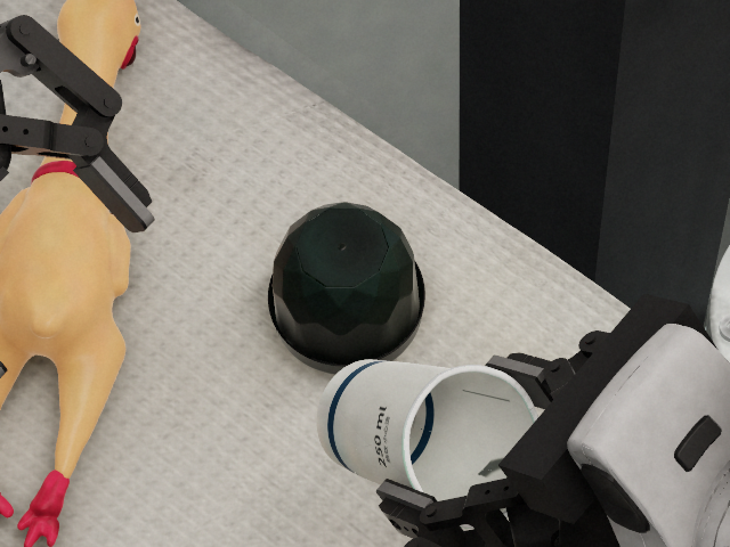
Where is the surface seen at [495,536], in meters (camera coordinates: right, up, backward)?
(0.054, -0.108, -1.010)

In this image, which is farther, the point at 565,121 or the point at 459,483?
the point at 565,121

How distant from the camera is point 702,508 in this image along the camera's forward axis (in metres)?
0.886

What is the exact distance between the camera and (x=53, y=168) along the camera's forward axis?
4.275 feet

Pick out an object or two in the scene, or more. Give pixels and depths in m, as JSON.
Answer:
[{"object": "black lid", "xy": [317, 365], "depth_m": 1.272}]

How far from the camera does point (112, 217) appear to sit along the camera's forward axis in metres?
1.315

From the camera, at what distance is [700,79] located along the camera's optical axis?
158.3 cm

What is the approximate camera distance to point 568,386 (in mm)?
920

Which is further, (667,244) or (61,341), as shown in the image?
(667,244)

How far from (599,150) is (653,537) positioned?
0.704 m

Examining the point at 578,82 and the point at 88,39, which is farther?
the point at 578,82

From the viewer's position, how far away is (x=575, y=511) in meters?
0.900

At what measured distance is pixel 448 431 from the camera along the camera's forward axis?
112.3 centimetres

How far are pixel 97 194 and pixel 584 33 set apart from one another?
49.1 centimetres

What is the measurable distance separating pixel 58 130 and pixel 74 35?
0.323 meters

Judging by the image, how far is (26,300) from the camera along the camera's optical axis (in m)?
1.241

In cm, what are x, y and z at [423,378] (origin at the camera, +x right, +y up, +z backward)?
(2.5, -4.5, -105.6)

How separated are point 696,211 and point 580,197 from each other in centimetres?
15.7
